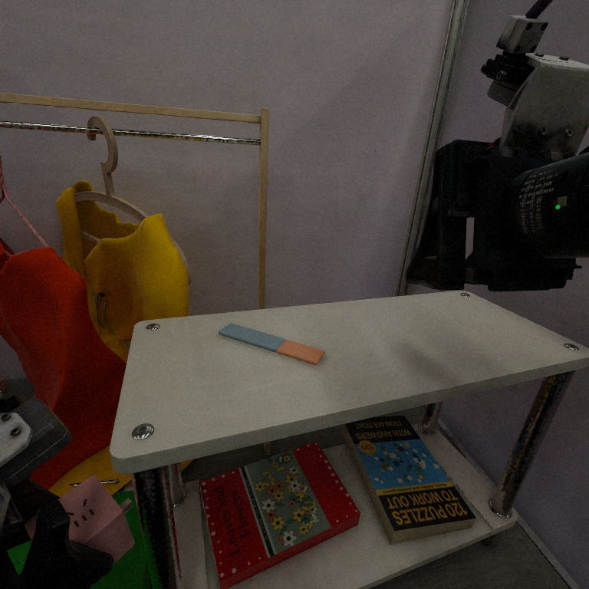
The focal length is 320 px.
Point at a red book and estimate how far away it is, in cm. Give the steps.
Location: (281, 496)
Opposite edges: (209, 537), (337, 475)
Size in pixels = √((337 - 209)² + (537 - 475)²) = 142 px
Real size ≈ 19.6 cm
Distance = focal length × real size / size in pixels = 320 × 19.6 / 142 = 44.2 cm
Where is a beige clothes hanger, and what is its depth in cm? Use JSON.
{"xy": [110, 190], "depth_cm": 52.4}
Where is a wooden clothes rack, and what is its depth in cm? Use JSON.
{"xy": [6, 99], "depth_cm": 45.2}
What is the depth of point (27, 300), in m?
0.46
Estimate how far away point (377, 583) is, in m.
0.41
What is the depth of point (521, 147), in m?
0.21
